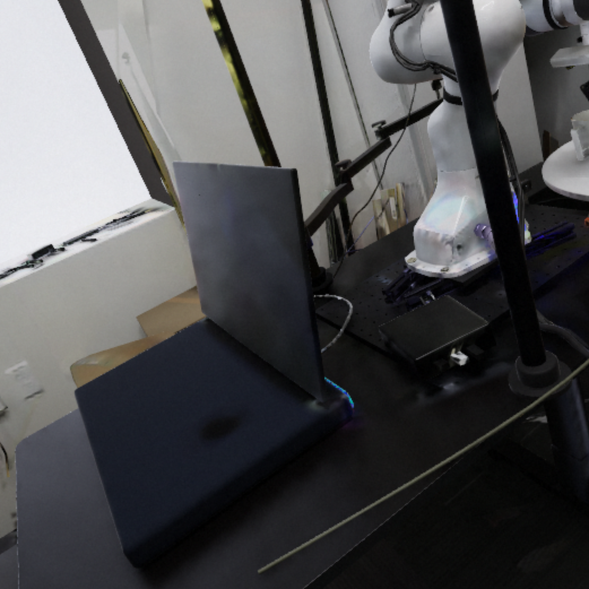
Taking depth into account, the slat @ (388, 224) and the laptop @ (144, 442) are 57.9 inches apart.
In reality, the black box @ (457, 340) is 4.9 inches wide.
Comparing how far the slat @ (388, 224) and the laptop @ (144, 442) are from the camera, the nearer is the laptop.
